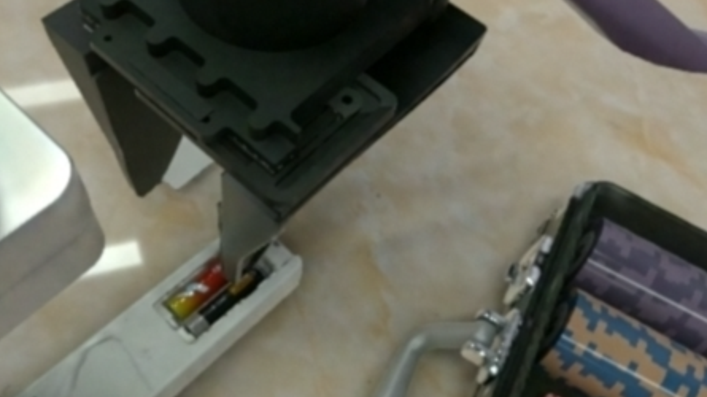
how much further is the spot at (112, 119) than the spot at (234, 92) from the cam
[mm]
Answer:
41 mm
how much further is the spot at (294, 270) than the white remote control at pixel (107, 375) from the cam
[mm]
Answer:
40 mm
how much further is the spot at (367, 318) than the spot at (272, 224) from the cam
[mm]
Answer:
116 mm
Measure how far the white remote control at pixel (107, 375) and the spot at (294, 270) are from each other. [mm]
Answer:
85 mm
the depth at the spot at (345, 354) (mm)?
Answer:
273 mm
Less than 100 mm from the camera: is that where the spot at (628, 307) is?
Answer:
No
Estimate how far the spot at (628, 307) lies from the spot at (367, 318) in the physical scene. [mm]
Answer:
113 mm
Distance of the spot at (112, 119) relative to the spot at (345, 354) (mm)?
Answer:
139 mm
